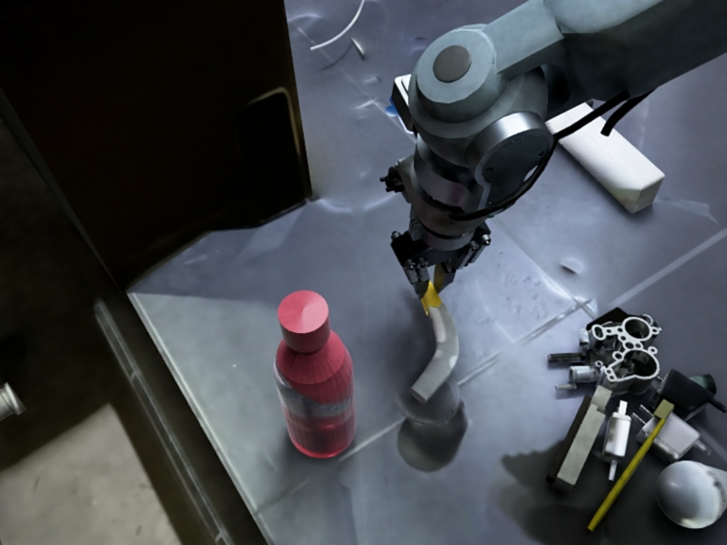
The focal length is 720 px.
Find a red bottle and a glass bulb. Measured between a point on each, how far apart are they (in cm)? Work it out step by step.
Red bottle: pixel (318, 411), depth: about 60.6 cm
Glass bulb: pixel (691, 501), depth: about 61.5 cm
Gap across the image: about 32.7 cm
Depth gap = 61.5 - 60.6 = 0.9 cm
Total distance = sqrt(gap across the image^2 + depth gap^2) = sqrt(32.7^2 + 0.9^2) = 32.7 cm
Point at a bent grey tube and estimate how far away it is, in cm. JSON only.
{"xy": [440, 373], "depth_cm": 70.7}
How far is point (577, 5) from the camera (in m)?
0.432
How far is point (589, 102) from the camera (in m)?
0.943
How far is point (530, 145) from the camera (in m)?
0.467
